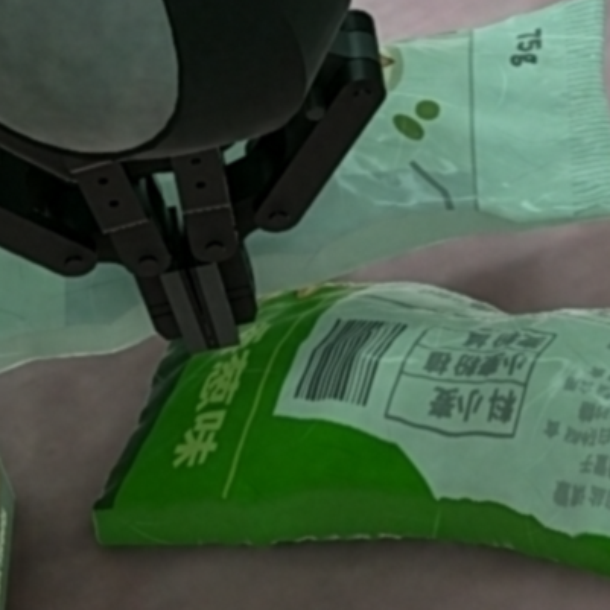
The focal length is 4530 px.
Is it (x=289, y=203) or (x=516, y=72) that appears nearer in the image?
(x=289, y=203)

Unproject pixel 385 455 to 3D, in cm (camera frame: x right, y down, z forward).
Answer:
(2.2, 4.1, 122.3)

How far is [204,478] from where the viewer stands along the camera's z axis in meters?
1.250

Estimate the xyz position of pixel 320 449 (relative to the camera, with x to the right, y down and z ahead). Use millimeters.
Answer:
(4, 39, 1231)

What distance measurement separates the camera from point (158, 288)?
117.2 cm

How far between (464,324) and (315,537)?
0.071 m

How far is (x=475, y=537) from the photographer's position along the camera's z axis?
1218 millimetres

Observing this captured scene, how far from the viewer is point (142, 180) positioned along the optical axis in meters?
1.144

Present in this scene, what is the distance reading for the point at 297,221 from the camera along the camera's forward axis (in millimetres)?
1151

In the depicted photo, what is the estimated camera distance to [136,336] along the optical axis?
1211 mm

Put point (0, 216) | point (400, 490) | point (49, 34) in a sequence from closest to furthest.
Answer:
1. point (49, 34)
2. point (0, 216)
3. point (400, 490)

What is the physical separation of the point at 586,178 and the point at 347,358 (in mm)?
88

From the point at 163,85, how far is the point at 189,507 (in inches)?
15.24

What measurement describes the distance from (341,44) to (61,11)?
25.5cm

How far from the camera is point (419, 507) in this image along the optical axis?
1.221 meters

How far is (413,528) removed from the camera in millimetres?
1227

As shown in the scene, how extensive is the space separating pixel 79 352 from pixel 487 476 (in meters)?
0.114

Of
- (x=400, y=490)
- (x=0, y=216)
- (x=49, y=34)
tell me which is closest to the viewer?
(x=49, y=34)

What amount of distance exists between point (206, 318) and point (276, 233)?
33 millimetres

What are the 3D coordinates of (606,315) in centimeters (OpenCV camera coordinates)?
(8.2, 0.3, 123.2)

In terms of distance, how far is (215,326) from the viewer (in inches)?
46.47

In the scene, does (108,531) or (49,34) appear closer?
(49,34)
